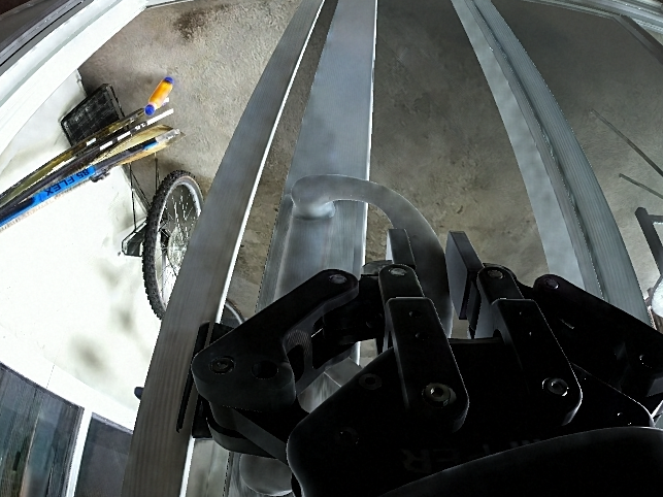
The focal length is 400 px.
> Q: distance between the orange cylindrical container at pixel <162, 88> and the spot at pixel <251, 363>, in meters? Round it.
around 1.43 meters
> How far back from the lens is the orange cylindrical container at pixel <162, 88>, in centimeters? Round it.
around 125 centimeters
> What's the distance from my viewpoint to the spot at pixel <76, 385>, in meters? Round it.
around 1.31 meters
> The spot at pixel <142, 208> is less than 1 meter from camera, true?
nope
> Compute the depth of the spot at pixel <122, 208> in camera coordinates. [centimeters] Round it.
around 168 centimeters
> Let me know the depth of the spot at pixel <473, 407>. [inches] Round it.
around 3 inches
